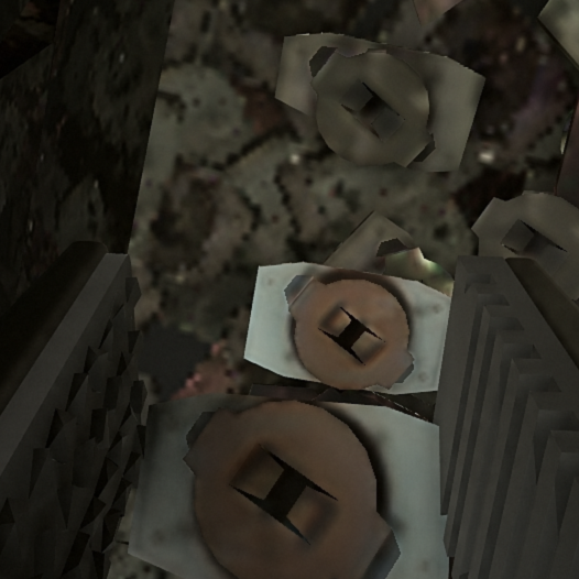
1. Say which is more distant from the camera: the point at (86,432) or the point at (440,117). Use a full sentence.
Of the pair the point at (86,432) and the point at (440,117), the one farther out is the point at (440,117).
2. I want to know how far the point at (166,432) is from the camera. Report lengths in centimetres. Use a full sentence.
The point at (166,432) has a depth from the camera of 7.2 centimeters.
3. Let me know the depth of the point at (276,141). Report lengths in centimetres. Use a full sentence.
Along the camera's viewing axis, the point at (276,141) is 11.3 centimeters out.
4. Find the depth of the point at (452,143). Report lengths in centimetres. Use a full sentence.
Measured from the camera, the point at (452,143) is 11.1 centimeters away.
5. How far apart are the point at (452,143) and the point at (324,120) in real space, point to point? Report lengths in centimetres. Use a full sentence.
The 3D distance between the point at (452,143) and the point at (324,120) comes to 2.0 centimeters.
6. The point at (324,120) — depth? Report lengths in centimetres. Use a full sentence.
From the look of it, the point at (324,120) is 10.8 centimeters from the camera.
